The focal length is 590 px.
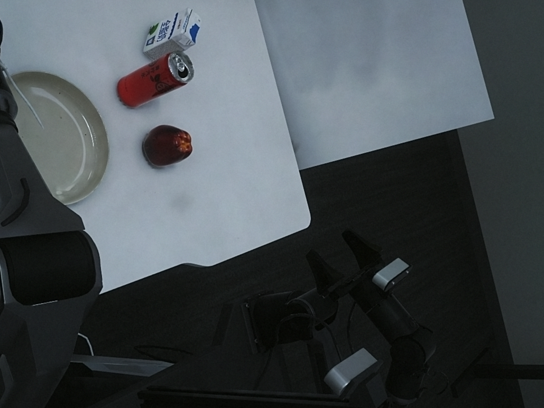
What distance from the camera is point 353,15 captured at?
125.2 centimetres

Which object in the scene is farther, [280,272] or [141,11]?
[280,272]

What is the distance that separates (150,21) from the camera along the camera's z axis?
111.7cm

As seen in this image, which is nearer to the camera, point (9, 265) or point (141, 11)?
point (9, 265)

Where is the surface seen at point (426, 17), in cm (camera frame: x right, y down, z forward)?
(30.4, -36.9, 116.3)

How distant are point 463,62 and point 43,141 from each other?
784 millimetres

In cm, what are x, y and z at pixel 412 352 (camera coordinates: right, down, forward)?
(22.5, 23.7, 93.9)

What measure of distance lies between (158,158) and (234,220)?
0.238m

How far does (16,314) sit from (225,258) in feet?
2.326

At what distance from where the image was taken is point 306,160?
1.426 metres

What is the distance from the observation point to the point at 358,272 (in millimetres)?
1014

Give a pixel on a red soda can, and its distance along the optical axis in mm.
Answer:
(179, 64), 956 mm

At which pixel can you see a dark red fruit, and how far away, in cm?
(167,140), 101.2 cm

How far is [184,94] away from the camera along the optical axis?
3.782 ft

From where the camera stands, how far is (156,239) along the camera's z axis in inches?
40.95

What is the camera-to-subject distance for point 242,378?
3.648 ft

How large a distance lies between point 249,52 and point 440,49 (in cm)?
41.9

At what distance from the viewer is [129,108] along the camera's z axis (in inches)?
41.13

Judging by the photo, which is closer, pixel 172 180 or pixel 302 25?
pixel 172 180
